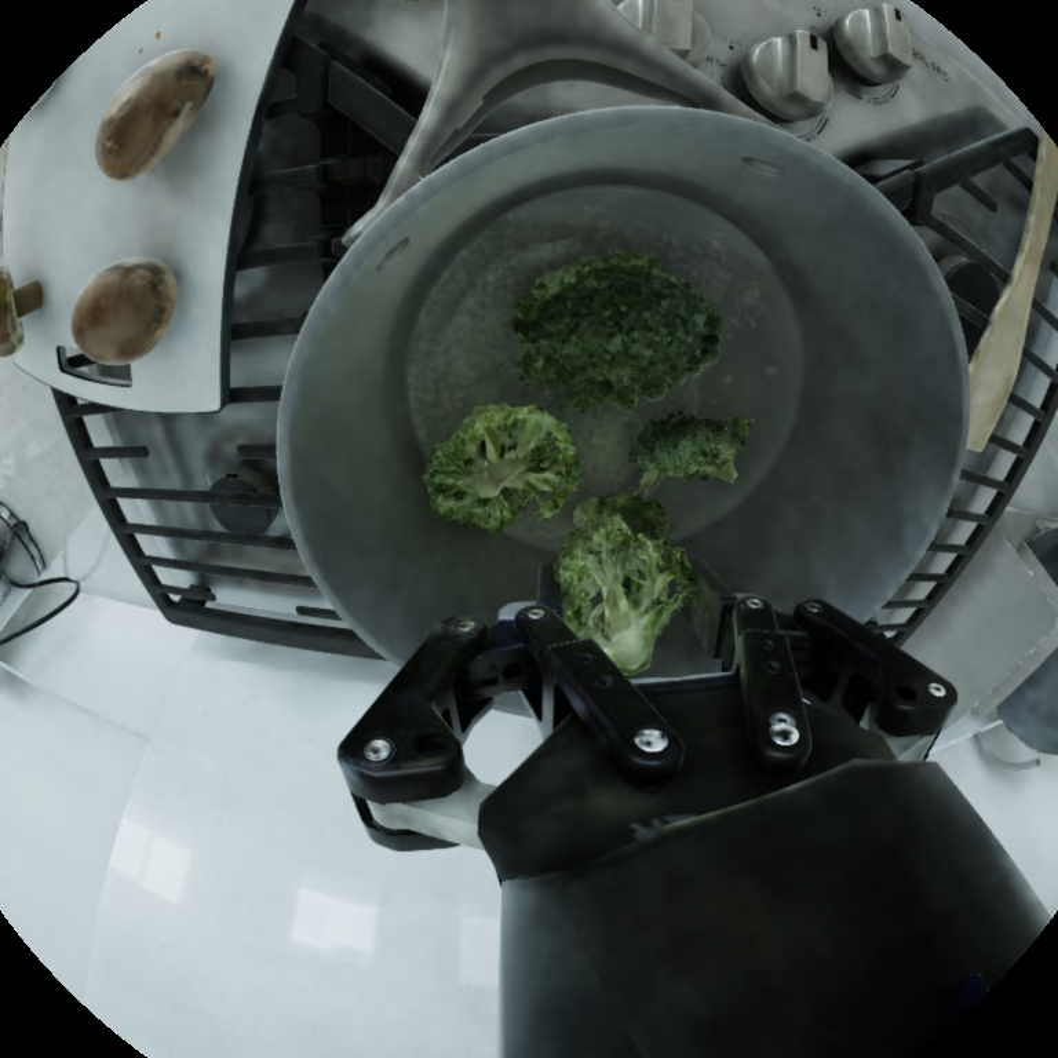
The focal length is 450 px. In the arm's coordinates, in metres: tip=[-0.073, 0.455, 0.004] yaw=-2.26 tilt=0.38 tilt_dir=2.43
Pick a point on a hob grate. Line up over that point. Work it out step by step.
Hob grate: at (267, 630)
Where the gripper would land: (608, 513)
Offset right in the image ≈ -0.258 m
Offset up in the image ≈ -0.144 m
Image right, in the arm's axes = (cos(yaw), sin(yaw)) = (cos(-2.26), sin(-2.26)) = (-0.636, -0.772)
Image up, in the arm's axes = (-sin(yaw), cos(yaw)) = (0.772, -0.636)
Move = offset right * image right + offset up * image up = -0.258 * (-0.636, -0.772) + (-0.144) * (0.772, -0.636) = (0.053, 0.291) m
Target = tip + move = (-0.073, 0.455) + (0.053, 0.291) = (-0.020, 0.746) m
Length of the move = sqrt(0.053^2 + 0.291^2) = 0.296 m
Already lined up (within 0.02 m)? 0.296 >= 0.02, so no
